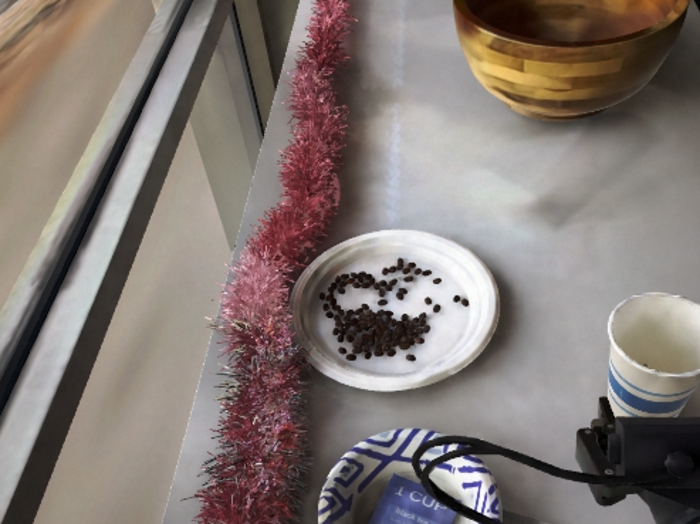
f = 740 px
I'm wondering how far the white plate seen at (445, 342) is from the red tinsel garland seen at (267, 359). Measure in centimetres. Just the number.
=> 18.4
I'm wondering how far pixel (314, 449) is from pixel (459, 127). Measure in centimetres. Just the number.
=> 52.3
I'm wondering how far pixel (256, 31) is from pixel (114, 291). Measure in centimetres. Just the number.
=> 89.0
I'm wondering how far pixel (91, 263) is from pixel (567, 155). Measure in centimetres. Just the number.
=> 59.8
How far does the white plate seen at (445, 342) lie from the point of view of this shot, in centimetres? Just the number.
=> 75.8
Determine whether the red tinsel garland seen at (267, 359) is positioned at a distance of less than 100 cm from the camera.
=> Yes.
